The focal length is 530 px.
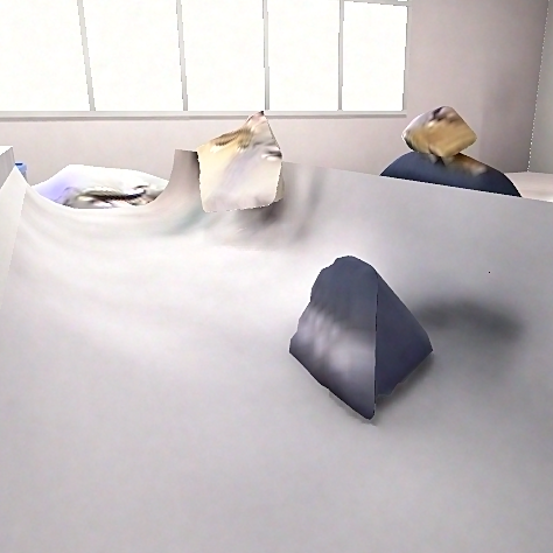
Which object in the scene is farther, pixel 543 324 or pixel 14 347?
pixel 543 324

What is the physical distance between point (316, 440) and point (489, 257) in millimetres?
210

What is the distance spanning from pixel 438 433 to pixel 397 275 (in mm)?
205

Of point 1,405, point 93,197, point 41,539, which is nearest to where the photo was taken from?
point 41,539

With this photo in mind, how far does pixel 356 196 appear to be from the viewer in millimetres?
617

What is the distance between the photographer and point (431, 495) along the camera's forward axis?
26.8cm

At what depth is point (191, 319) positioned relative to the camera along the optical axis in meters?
0.521

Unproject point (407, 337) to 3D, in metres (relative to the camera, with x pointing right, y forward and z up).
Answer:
(0.093, 0.368, -0.043)

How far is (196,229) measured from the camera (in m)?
0.956

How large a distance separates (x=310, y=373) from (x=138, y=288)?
0.289 metres

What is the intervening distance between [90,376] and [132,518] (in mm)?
144

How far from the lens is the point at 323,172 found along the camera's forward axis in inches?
27.64

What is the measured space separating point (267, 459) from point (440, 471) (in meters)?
0.096

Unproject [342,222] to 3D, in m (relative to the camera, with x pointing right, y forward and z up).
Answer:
(0.079, 0.630, 0.065)

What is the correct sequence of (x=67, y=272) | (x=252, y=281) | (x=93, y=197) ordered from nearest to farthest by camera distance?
(x=67, y=272), (x=252, y=281), (x=93, y=197)

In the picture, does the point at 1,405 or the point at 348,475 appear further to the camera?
the point at 348,475

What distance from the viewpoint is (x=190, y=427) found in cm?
32.2

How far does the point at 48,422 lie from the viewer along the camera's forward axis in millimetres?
261

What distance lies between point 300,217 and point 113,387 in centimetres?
43.7

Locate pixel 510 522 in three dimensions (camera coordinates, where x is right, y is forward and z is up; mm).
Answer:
(113, 249, -119)

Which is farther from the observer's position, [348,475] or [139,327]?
[139,327]

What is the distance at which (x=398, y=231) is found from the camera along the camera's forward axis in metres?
0.530

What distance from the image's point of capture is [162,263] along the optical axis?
74.2 cm
